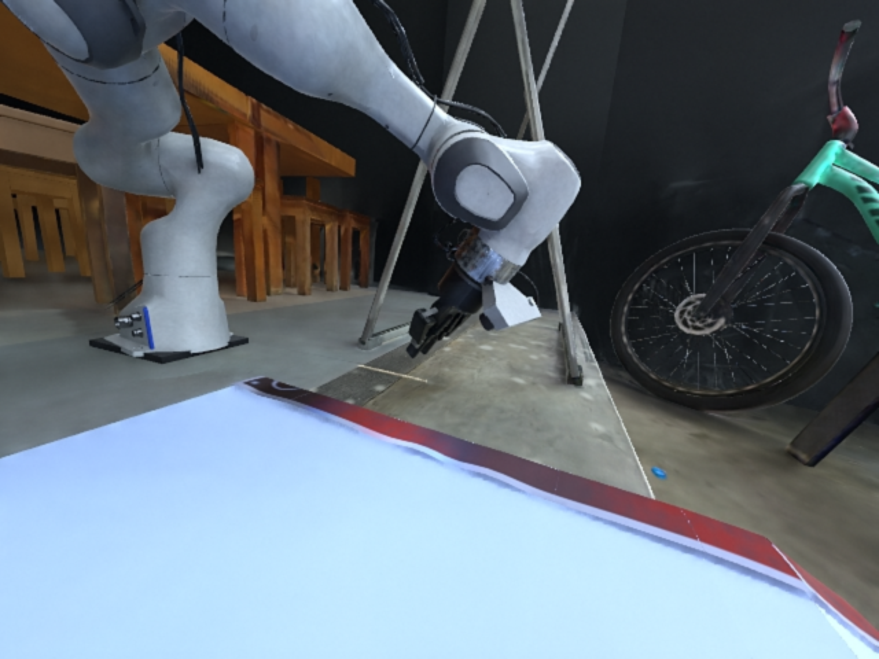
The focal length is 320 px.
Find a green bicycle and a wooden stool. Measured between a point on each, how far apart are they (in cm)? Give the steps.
Green bicycle: pixel (621, 346), depth ≈ 141.6 cm
Wooden stool: pixel (300, 262), depth ≈ 151.2 cm
Difference across the image ≈ 149.7 cm
Depth difference = 151.2 − 141.6 = 9.6 cm
Total distance = √(difference across the image² + depth difference²) = √(149.7² + 9.6²) = 150.0 cm
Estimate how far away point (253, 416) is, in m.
0.403
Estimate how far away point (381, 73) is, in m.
0.379
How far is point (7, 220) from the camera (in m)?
1.356
